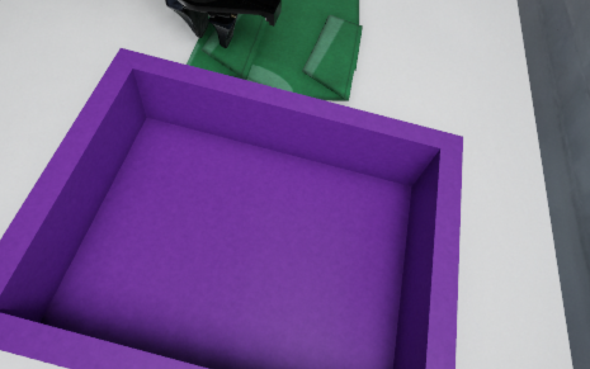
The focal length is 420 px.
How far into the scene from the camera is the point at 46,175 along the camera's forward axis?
342 millimetres

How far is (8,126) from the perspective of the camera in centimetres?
45.0

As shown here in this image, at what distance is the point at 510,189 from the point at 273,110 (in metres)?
0.290

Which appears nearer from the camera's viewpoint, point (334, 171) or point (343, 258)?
point (343, 258)

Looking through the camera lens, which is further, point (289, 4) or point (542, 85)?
point (542, 85)

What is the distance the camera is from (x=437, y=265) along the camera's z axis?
1.135 ft

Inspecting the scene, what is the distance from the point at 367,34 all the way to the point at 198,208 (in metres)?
0.345

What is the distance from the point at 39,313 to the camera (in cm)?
35.2

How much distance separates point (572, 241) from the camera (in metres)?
0.785

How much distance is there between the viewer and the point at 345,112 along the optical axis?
0.414m

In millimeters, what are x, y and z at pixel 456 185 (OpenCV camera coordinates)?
(146, 1, 387)

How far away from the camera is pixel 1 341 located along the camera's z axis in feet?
0.916

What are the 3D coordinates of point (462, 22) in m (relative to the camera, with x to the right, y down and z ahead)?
(0.245, -0.238, 0.630)

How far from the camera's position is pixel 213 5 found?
42.7 cm

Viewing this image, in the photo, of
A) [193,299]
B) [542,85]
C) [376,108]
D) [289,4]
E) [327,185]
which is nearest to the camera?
[193,299]

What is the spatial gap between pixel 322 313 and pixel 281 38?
0.356 meters

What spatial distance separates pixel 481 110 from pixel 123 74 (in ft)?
1.396
